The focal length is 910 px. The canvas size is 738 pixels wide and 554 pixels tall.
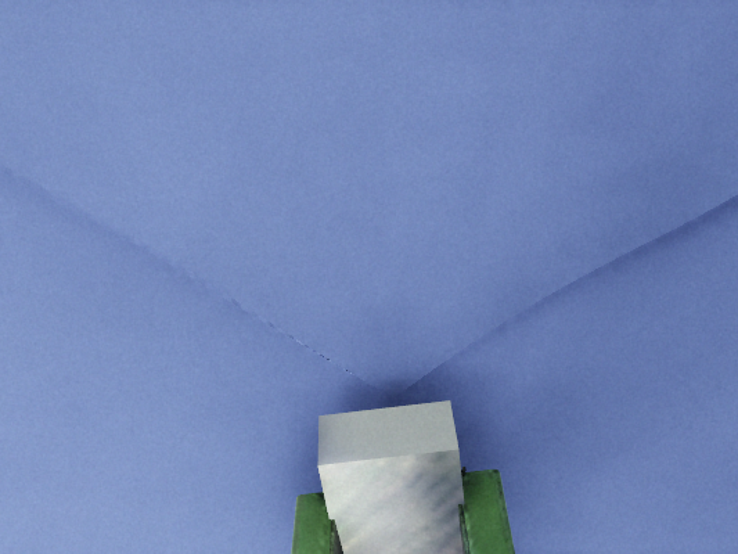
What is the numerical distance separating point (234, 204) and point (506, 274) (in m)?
0.046

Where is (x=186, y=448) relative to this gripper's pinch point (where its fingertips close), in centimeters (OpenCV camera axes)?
(-3.9, -1.3, 0.6)

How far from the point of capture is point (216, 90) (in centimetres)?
13.3

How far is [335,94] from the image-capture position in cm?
13.4

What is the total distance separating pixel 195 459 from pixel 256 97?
0.231ft

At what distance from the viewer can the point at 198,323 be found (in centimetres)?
15.6

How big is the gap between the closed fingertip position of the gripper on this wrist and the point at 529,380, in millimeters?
35

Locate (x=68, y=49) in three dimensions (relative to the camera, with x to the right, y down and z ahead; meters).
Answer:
(-0.043, -0.032, 0.130)

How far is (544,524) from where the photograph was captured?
7.14 inches

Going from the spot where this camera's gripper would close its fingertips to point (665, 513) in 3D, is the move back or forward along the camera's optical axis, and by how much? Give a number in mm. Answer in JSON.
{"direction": "forward", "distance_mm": 20}

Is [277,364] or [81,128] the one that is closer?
[81,128]

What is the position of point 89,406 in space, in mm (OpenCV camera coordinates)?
(-50, 23, 163)

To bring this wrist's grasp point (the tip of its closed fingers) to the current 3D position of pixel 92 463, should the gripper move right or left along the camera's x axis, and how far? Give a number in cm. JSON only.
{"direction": "left", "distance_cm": 5.7}

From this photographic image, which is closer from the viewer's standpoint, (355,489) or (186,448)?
(355,489)

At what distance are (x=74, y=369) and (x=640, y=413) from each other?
0.334 ft

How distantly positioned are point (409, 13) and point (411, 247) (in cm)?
3.7

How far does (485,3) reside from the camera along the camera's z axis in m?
0.127

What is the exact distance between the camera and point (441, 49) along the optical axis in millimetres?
131

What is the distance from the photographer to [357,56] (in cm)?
13.1

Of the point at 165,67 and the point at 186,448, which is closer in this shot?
the point at 165,67

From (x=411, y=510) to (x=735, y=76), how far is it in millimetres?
83

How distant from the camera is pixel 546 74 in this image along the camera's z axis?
0.132m

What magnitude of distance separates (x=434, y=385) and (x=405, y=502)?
0.95 inches

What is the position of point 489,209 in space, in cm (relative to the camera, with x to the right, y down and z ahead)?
(1.9, -1.1, 14.4)

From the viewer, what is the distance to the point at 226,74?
132 mm
